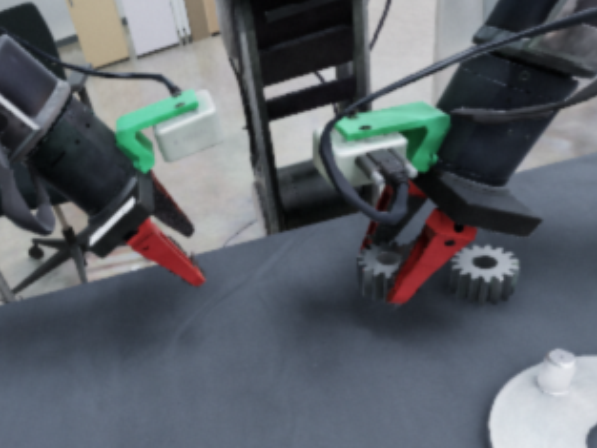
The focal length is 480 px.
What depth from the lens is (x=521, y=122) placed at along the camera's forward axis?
1.037ft

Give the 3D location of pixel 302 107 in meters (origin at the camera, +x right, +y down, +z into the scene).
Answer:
(-0.017, -0.161, 0.754)

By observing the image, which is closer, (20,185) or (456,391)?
(456,391)

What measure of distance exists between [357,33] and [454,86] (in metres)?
0.442

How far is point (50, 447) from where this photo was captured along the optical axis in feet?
1.008

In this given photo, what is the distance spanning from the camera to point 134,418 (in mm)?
329

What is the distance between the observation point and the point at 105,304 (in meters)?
0.438

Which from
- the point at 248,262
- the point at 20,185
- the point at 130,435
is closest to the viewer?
the point at 130,435

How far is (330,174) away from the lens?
24.1cm

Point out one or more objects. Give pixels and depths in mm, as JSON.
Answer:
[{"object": "silver gear", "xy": [380, 262], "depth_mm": 391}]

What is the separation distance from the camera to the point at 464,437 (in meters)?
0.323

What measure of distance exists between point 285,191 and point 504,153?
508mm

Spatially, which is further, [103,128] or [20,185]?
[20,185]

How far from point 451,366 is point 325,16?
51.4 centimetres

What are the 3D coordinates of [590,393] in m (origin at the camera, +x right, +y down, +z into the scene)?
(0.155, 0.104, 0.340)

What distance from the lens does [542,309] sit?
40.8cm

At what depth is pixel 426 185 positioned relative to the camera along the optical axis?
331 millimetres

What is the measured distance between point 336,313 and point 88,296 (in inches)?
9.57
